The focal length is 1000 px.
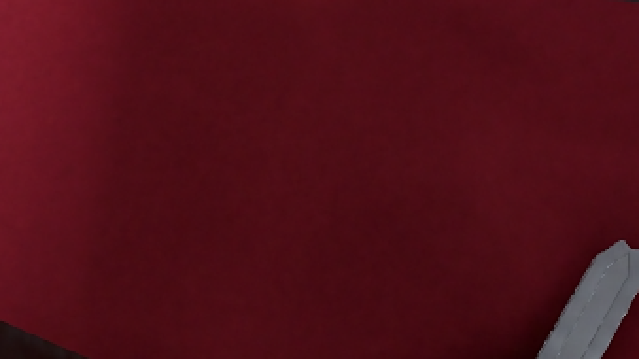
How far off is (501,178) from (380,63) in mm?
23

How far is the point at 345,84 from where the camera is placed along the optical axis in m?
0.138

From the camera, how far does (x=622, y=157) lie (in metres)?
0.134

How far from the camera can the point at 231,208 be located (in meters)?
0.133

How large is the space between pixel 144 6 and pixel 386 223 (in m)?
0.046

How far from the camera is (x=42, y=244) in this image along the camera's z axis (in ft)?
0.433

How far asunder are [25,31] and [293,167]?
4.2 centimetres

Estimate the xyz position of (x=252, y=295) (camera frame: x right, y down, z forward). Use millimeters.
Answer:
(-9, 15, 128)

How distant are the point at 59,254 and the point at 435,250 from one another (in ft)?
0.159

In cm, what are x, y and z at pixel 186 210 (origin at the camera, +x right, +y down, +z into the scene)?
(-1.7, 0.4, 13.3)

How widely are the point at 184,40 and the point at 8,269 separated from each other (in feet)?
0.127

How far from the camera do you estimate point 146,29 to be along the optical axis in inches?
5.60

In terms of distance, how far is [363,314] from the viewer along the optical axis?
0.127m

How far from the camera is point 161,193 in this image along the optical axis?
134 mm

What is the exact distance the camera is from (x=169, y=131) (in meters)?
0.137

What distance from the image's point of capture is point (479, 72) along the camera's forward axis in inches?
5.41

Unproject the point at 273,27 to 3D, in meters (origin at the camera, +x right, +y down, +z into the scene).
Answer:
(-0.006, -0.021, 0.141)
